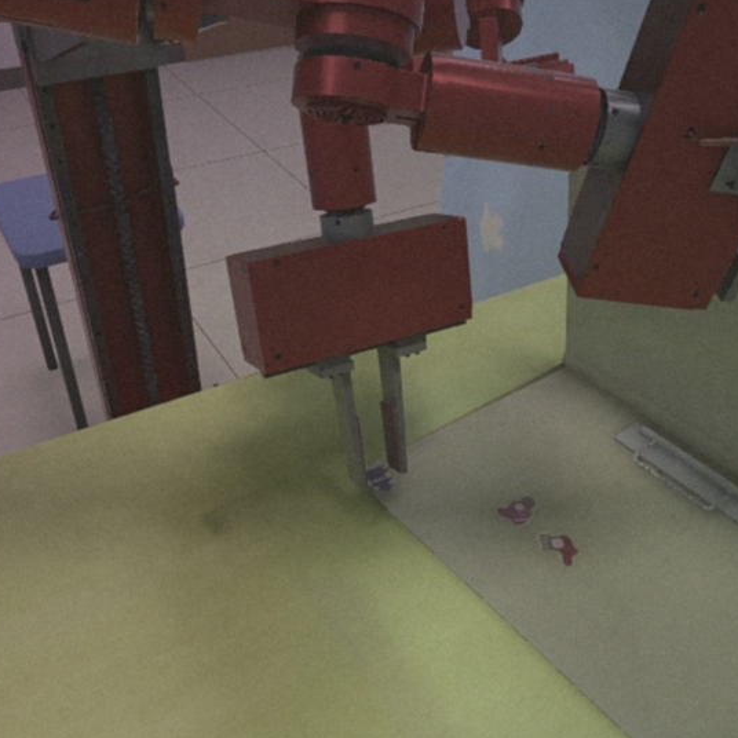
Q: Quick one: depth of the toadstool sticker @ (562, 543), in centimetres?
A: The depth is 60.0 centimeters.
Q: Using depth, how far is the toadstool sticker @ (562, 543) from the spot at (603, 507), in centimetres?
A: Around 5.4 centimeters, point to point.
Q: What is the distance between the camera and the spot at (141, 190), in centimetres?
A: Depth: 102.6 centimeters.
Q: Based on this photo, what's the distance between the spot at (141, 190) and the spot at (684, 26), in centimetres?
A: Roughly 80.0 centimeters in a straight line.
Q: What distance is there between the spot at (726, 654) and the spot at (22, 335), in centimetres?
A: Straight line: 184.9 centimeters.
Q: Work out how far the spot at (603, 507) is from the camera's viewpoint. In centimetres, please.
A: About 63.1 centimeters from the camera.
Q: Give me the range from the camera to the spot at (684, 26). In centimetres, please.
A: The depth is 34.8 centimeters.
Q: From the camera's viewpoint, is the spot at (22, 335) closer in than the spot at (70, 266)?
A: nope
